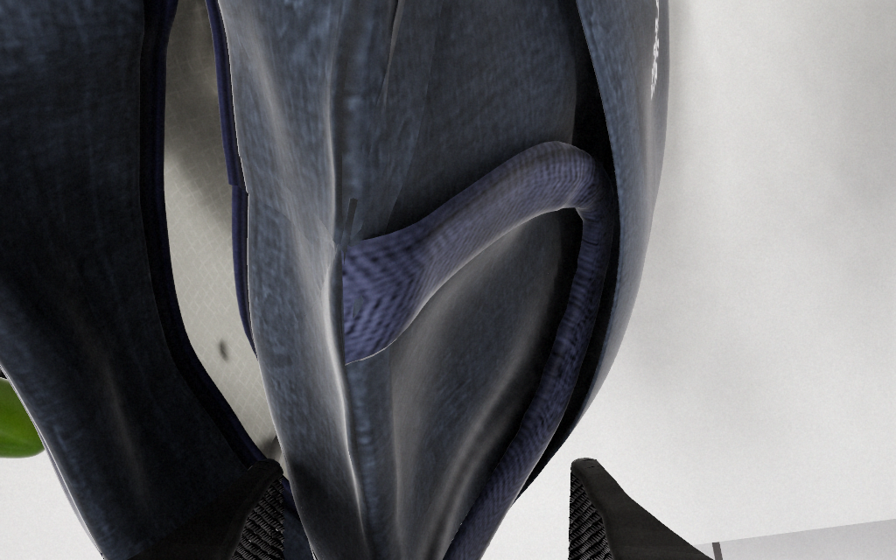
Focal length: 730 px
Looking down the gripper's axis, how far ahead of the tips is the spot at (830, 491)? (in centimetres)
20.5 centimetres
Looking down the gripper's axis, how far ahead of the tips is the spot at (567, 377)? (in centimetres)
3.2 centimetres
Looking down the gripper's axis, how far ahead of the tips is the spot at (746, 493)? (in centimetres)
21.3 centimetres
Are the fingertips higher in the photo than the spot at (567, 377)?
no
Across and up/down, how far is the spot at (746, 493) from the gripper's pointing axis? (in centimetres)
right 17.2 centimetres / down 13.1 centimetres
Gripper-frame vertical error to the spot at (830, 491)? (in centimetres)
down 12.5 centimetres
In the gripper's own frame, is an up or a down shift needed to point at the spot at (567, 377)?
up
